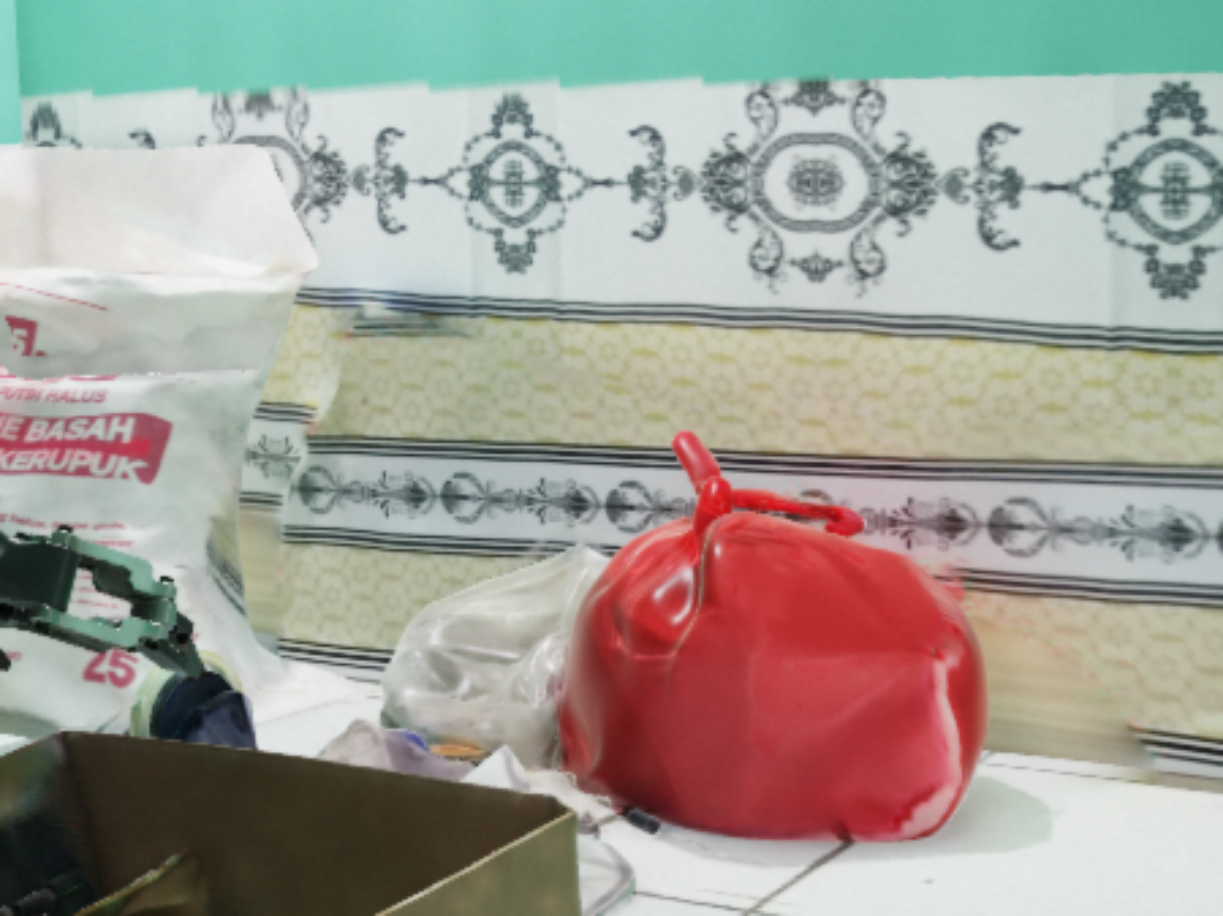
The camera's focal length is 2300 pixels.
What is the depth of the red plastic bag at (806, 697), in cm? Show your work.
Physical size ≈ 28.0 cm
Endpoints: (587, 589), (972, 779)
Size in pixels = √((972 − 587)² + (779 − 589)²) = 429 px
Distance from the camera = focal length × physical size ÷ size in pixels = 2300 × 28.0 ÷ 429 = 150.1 cm
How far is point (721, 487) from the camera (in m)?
1.511
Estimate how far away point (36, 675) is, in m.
1.770
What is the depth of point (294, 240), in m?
1.807
